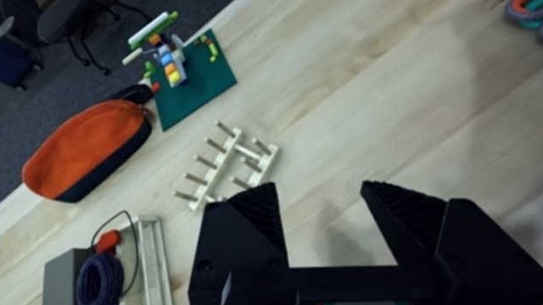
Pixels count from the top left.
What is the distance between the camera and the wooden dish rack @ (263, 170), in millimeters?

371 mm

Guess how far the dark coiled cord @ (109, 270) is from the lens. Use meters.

0.353 m

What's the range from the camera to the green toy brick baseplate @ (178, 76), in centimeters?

42.2 cm

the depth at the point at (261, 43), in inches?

18.7 in

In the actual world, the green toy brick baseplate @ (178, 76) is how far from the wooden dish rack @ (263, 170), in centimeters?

20.1 cm

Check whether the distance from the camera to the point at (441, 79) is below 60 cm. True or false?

true

